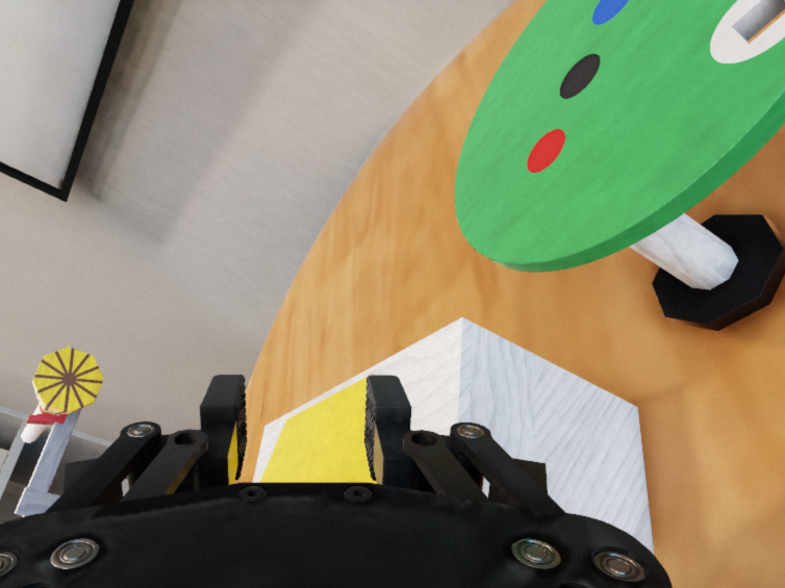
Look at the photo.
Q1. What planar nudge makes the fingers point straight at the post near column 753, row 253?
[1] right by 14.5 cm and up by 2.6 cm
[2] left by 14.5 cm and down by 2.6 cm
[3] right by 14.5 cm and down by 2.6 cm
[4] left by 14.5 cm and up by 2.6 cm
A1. [1] right by 14.5 cm and up by 2.6 cm

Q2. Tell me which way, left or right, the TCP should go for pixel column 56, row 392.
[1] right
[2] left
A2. [2] left

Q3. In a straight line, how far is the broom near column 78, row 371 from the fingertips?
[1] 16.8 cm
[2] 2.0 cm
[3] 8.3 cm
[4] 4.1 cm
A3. [1] 16.8 cm

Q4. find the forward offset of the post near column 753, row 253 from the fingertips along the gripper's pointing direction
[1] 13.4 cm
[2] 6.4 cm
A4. [2] 6.4 cm

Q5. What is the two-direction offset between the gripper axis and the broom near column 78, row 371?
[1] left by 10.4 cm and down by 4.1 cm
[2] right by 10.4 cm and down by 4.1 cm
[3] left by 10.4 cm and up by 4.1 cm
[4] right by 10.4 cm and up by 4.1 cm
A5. [1] left by 10.4 cm and down by 4.1 cm

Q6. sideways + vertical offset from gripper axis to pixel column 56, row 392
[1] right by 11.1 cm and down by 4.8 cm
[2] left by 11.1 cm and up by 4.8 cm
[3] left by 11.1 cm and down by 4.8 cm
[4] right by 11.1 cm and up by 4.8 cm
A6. [3] left by 11.1 cm and down by 4.8 cm

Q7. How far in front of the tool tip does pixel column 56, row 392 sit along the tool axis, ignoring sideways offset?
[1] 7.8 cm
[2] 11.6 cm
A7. [2] 11.6 cm

